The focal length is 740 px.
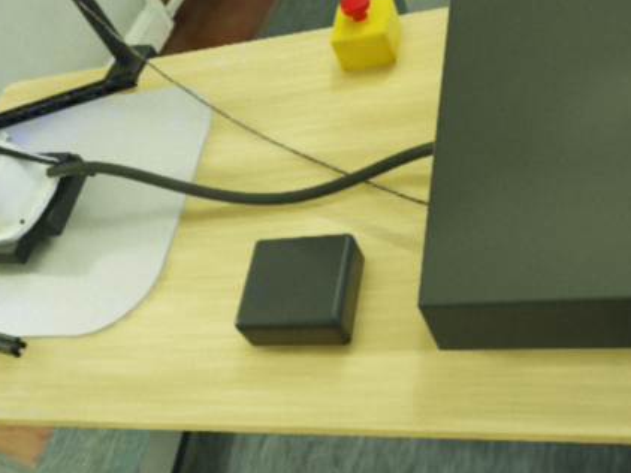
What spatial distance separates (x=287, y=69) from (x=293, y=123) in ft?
0.384

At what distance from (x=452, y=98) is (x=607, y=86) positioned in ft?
0.527

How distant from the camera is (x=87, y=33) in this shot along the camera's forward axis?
7.741 ft

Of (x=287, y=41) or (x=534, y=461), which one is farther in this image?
(x=534, y=461)

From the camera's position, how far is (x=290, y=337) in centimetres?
78.0

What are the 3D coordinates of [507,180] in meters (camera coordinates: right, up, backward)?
(0.187, 0.055, -0.719)

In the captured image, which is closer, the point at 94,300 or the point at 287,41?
the point at 94,300

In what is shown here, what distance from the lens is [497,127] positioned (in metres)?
0.763

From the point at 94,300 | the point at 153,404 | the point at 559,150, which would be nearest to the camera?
the point at 559,150

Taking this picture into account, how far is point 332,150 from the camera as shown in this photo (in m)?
0.960

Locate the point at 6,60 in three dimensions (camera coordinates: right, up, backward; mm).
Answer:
(-859, 489, -2105)

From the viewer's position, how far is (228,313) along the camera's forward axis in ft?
2.833

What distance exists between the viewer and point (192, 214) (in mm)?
982

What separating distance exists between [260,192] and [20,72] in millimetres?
1472

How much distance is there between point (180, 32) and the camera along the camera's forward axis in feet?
8.767

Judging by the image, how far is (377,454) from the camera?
1.489 meters

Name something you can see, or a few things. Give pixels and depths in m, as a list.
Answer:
- small black box [277, 297]: 0.784 m

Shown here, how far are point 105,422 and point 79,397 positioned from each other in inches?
2.14
